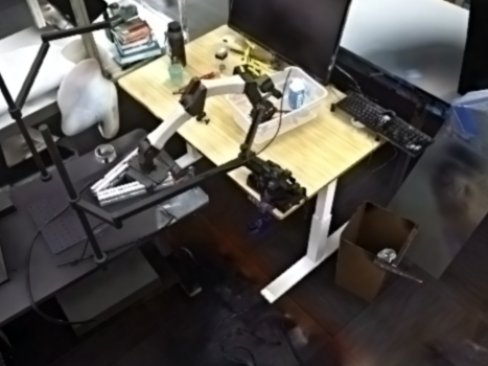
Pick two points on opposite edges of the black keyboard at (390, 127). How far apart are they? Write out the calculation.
Actual span ≈ 43.2 cm
Opposite edges: (344, 98), (425, 149)
Apparent span = sqrt((425 - 344)^2 + (149 - 98)^2) = 96 px
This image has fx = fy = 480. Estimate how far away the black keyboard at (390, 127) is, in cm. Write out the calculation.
Depth = focal length * actual span / apparent span = 480 * 43.2 / 96 = 216.0 cm
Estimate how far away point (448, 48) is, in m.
2.51
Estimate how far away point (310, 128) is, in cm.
219.9
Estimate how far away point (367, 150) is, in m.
2.09
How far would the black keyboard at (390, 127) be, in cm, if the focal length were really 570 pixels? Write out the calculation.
Depth = focal length * actual span / apparent span = 570 * 43.2 / 96 = 256.5 cm
